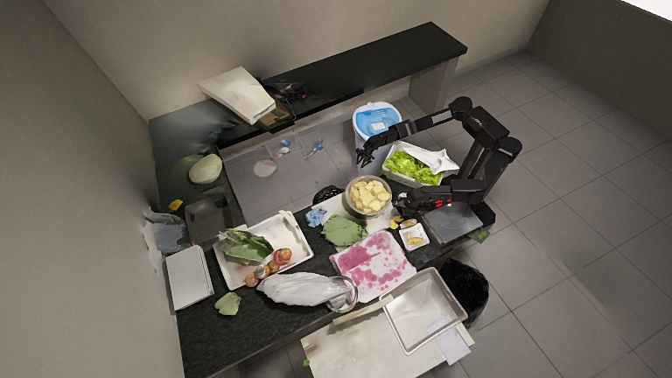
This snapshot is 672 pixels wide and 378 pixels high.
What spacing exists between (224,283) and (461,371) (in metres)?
1.889

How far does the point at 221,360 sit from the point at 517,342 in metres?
2.196

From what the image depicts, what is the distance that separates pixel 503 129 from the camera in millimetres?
1646

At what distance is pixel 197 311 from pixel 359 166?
6.632ft

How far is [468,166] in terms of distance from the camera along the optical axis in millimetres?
2157

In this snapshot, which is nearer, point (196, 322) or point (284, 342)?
point (196, 322)

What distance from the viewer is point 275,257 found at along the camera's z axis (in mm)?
1703

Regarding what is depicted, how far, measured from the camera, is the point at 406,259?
1.699m

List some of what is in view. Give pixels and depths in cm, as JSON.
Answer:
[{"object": "steel bowl", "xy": [349, 197], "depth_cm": 189.1}, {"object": "translucent plastic tub", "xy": [419, 290], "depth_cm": 176.9}, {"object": "pink stained white square", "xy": [379, 250], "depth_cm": 173.9}, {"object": "white carrier bag", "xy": [321, 285], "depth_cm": 150.8}, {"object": "small white square dish", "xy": [414, 233], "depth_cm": 179.7}]

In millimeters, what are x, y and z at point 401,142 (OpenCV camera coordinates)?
(466, -335, 2026)

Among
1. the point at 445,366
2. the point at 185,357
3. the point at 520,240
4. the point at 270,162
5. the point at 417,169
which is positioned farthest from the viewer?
the point at 270,162

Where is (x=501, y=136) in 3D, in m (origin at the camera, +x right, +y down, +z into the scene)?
(0.949, -0.298, 1.620)

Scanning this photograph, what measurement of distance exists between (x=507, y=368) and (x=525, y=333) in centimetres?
31.7

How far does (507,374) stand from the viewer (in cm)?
213.9

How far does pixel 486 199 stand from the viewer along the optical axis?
2950mm

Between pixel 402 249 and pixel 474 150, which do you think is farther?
pixel 474 150

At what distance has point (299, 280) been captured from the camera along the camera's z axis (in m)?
1.562

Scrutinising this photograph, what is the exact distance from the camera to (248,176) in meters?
3.340
